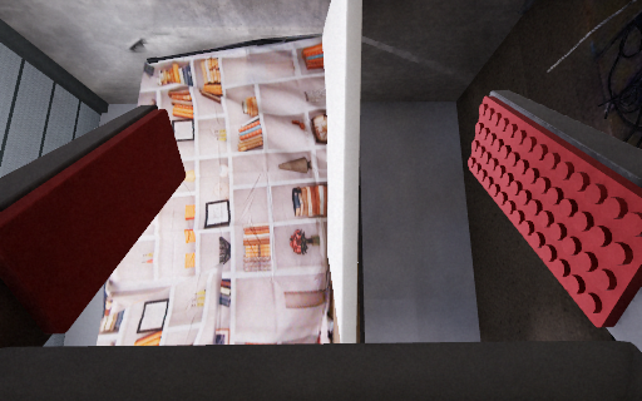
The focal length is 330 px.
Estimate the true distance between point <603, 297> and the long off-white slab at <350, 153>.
39.7 centimeters
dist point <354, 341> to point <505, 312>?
151.3 centimeters
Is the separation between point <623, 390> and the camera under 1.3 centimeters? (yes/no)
no
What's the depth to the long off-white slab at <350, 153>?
43.9 centimeters
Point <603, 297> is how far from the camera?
5.0 centimeters
